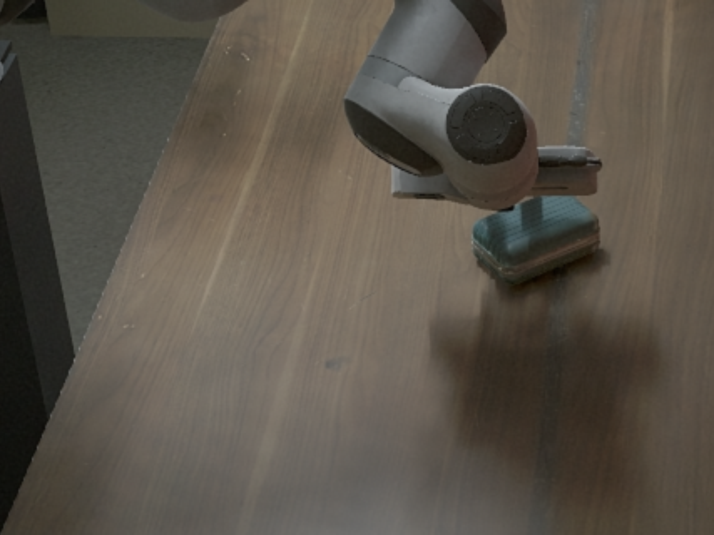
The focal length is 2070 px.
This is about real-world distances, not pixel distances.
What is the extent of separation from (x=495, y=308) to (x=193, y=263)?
332 millimetres

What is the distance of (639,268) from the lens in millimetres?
2132

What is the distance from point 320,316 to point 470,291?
15.7 centimetres

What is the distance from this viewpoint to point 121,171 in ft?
12.933

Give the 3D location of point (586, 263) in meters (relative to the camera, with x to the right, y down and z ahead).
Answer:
(0.237, -0.004, 2.145)

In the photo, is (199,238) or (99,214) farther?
(99,214)

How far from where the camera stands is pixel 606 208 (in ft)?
7.291

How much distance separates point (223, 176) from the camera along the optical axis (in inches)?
91.48

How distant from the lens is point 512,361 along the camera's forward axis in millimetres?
2024

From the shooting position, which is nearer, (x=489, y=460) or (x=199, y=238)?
(x=489, y=460)

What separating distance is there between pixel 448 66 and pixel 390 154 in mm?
94

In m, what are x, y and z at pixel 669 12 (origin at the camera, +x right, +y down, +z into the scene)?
(0.385, -0.314, 2.548)

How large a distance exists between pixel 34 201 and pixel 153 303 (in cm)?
57.8

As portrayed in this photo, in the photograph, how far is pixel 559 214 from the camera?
2134 millimetres

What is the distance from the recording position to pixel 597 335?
2048mm

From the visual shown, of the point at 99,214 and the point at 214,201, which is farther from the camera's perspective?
the point at 99,214

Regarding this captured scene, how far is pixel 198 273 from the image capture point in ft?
7.148
